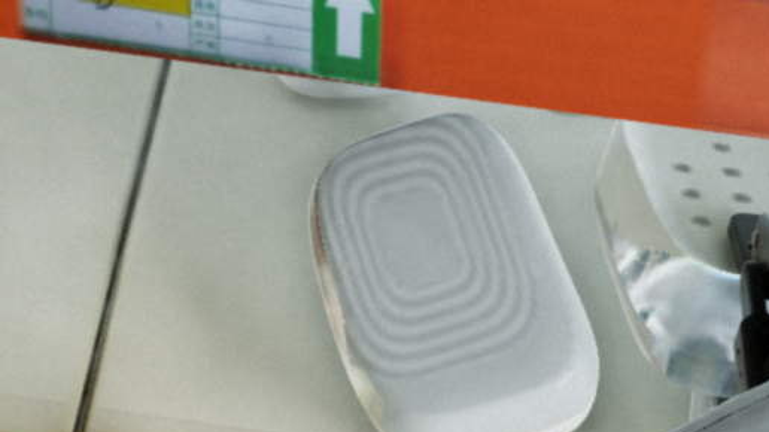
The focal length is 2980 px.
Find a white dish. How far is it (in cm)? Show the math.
Pixel: (449, 300)
Opposite edges: (332, 331), (560, 255)
Size in the image = sqrt((560 - 332)**2 + (331 - 255)**2) = 240 px
Real size ~ 8.9 cm
Depth = focal length * real size / size in the image = 2980 * 8.9 / 240 = 110.5 cm
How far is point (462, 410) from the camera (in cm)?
108.0
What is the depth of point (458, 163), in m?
1.120
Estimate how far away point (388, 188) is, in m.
1.114
